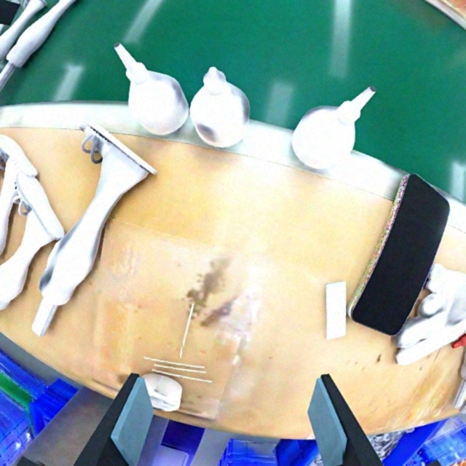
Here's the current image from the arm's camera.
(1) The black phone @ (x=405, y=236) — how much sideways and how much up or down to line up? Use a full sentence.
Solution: In the plane normal to the approach direction, the tool must move to align with the black phone by 6.5 inches to the right and 2.5 inches up.
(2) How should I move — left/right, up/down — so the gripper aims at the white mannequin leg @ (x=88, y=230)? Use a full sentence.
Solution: To point right at the white mannequin leg @ (x=88, y=230), I need to shift 4.9 inches to the left and 2.7 inches up.
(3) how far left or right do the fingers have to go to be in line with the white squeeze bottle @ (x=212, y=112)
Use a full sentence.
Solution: The side offset from the fingertips to the white squeeze bottle @ (x=212, y=112) works out to 0.5 inches to the left.
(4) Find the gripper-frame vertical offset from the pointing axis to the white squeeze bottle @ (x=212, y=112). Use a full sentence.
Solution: The up/down move of the end effector in its own frame that lines it up with the white squeeze bottle @ (x=212, y=112) is 6.0 inches up.
